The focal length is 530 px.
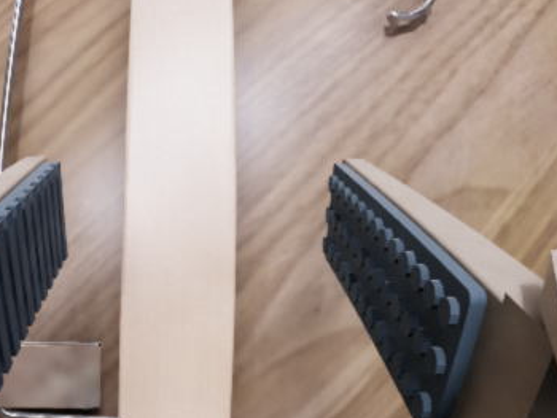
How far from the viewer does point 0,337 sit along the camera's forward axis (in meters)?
0.057

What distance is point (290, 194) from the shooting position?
0.150m

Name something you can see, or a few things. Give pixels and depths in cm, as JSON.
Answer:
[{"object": "wooden hanger bar", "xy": [180, 216], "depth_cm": 13.0}]

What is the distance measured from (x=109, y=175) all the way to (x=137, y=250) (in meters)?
0.029

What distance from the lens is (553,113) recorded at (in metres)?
0.175

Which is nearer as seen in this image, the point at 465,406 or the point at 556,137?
the point at 465,406

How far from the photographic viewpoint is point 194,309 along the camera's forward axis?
0.126 m

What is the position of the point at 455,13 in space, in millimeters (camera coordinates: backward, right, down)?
(-176, 65, -70)

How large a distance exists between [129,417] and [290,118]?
0.309ft

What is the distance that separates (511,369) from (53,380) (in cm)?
10.9

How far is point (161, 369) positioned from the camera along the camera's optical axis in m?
0.121

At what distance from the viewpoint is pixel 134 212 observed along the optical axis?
12.7 cm

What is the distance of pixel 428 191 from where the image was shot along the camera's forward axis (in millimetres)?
158

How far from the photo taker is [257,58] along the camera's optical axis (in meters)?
0.158

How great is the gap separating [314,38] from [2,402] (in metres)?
0.138

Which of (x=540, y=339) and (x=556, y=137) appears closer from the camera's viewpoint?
(x=540, y=339)

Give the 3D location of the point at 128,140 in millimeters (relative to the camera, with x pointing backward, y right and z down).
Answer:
(-131, -38, -18)
